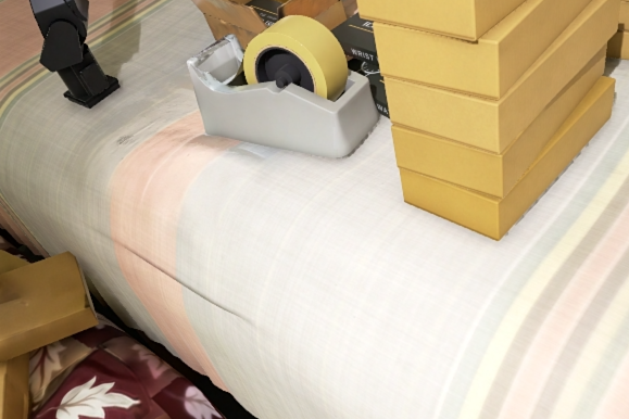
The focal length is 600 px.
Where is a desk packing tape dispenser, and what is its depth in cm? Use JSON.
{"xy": [340, 126], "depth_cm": 63.4}
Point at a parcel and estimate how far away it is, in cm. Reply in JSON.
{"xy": [40, 316], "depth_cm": 84.2}
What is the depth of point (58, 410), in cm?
80.9
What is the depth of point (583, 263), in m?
0.491
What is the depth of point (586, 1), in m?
0.499
